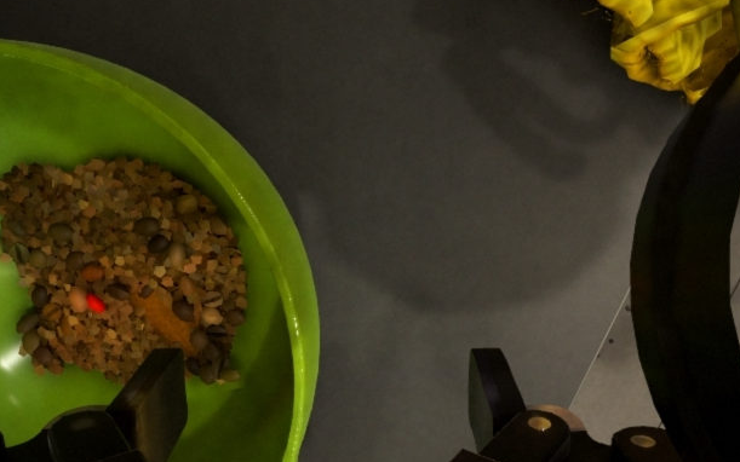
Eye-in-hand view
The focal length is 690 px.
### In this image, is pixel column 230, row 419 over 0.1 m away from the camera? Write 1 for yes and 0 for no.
1

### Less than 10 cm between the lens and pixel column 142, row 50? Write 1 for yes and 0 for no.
0

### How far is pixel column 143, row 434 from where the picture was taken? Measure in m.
Roughly 0.148 m

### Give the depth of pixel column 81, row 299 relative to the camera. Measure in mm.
Roughly 287 mm

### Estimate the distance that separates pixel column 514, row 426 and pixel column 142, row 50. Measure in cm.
Roughly 22.0 cm

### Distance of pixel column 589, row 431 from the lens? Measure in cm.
Roughly 119.7 cm

